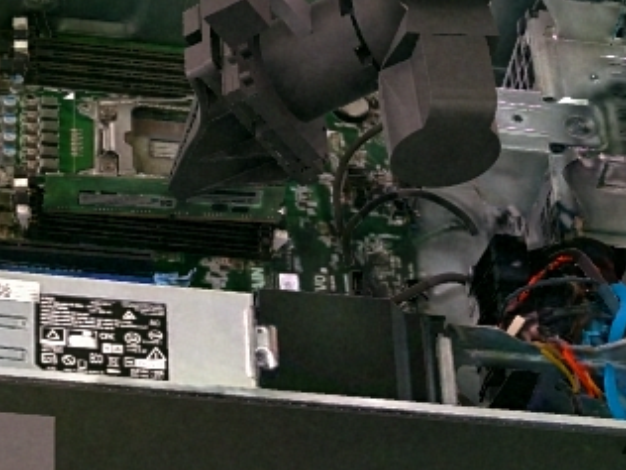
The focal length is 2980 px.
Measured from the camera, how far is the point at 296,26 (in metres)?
1.55

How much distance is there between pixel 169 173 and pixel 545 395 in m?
0.30

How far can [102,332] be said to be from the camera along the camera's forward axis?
1.44m

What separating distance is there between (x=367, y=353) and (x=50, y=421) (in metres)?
0.54

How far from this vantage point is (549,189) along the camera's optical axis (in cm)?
167.9

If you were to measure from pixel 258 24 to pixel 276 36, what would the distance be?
0.223 ft

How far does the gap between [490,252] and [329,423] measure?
23.4 centimetres

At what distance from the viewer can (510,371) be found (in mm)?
1572

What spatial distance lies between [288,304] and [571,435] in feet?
0.51

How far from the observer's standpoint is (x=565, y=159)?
1682mm

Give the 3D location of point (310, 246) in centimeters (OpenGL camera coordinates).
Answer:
(-0.2, -0.7, -170.9)

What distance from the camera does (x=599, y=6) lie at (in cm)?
173.3

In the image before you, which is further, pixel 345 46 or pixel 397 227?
pixel 397 227

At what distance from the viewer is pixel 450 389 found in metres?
1.47

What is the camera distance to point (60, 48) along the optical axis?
1.78 meters

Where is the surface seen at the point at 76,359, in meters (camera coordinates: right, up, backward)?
(-0.113, -0.060, -1.421)

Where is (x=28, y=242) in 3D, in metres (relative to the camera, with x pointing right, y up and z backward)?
(-0.157, -0.004, -1.653)

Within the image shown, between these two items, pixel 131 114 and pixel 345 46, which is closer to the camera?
pixel 345 46

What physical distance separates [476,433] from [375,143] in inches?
14.46

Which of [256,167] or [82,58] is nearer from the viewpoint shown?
[256,167]

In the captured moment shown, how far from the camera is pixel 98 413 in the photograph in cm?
142.0
